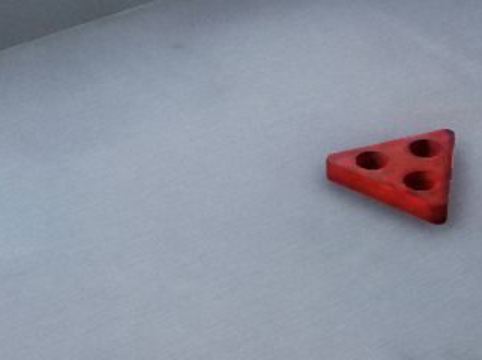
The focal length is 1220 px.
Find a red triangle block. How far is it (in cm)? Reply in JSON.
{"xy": [383, 167], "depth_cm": 46.7}
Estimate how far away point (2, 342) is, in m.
0.39
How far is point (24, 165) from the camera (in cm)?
47.2
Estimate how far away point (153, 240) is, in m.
0.43
